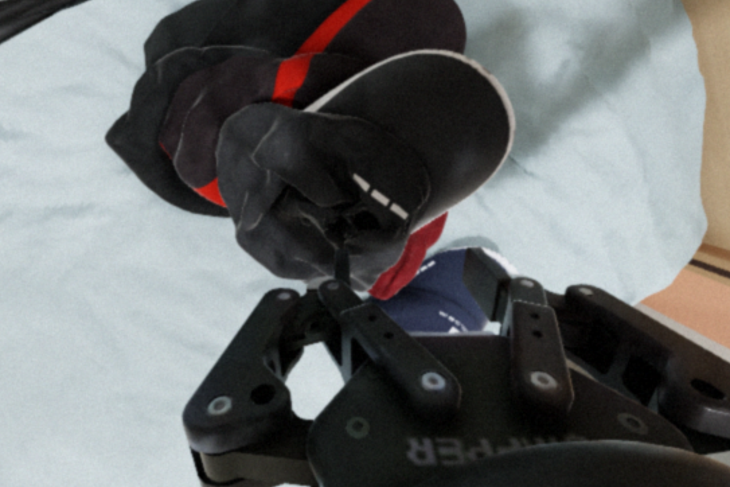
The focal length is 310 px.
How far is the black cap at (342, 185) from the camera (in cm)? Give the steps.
True size ~ 21.9 cm
Endpoints: (233, 223), (514, 127)
Apparent size = sqrt((514 - 233)**2 + (223 - 127)**2) = 297 px
Distance from the camera = focal length * true size / apparent size = 310 * 21.9 / 297 = 22.9 cm
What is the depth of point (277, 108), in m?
0.21
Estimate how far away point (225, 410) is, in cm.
6.9
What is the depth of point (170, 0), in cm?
26.9
